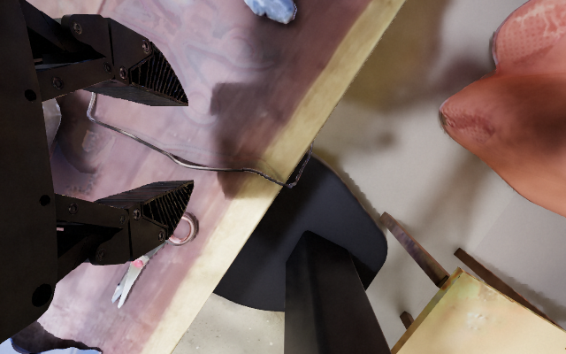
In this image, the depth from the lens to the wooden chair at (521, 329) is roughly 28.1 inches.
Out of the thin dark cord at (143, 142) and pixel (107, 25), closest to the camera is pixel (107, 25).
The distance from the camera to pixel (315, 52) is 9.6 inches.
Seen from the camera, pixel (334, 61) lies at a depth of 9.7 inches.
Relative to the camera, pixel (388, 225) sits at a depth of 42.2 inches.
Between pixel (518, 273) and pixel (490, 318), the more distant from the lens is pixel (518, 273).
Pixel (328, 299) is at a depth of 22.6 inches.
